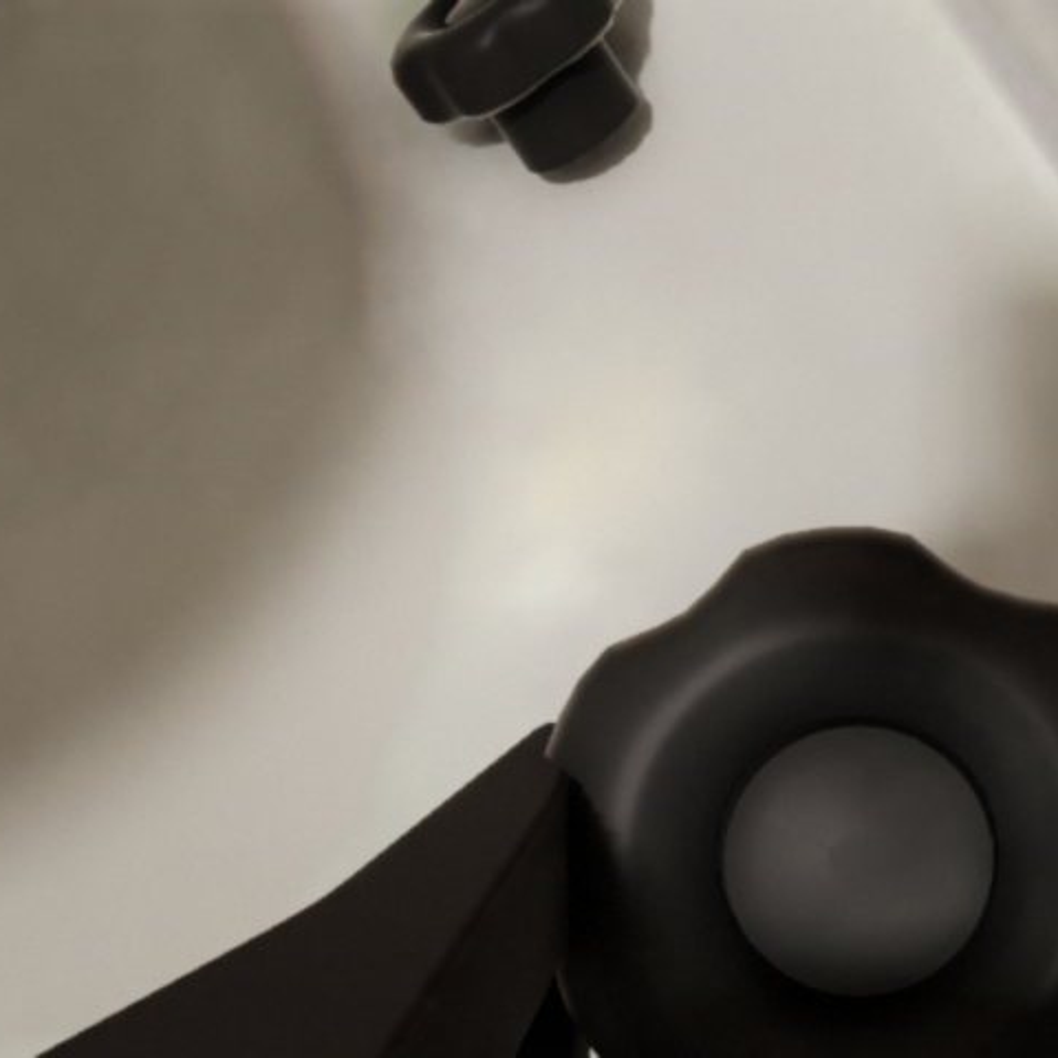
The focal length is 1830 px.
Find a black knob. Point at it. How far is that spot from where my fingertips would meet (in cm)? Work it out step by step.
Where the fingertips would meet: at (850, 806), depth ≈ 11.3 cm
Black knob: at (565, 93), depth ≈ 25.5 cm
Forward = object depth − fingertip depth = 25.5 − 11.3 = 14.2 cm
Right of the fingertips ≈ -3.4 cm
Down from the fingertips ≈ -7.8 cm
Straight-line distance = √(forward² + right² + down²) = √(14.2² + (-3.4)² + (-7.8)²) = 16.6 cm
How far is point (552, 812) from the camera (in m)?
0.091
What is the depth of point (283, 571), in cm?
27.3
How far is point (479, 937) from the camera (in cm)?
7.5
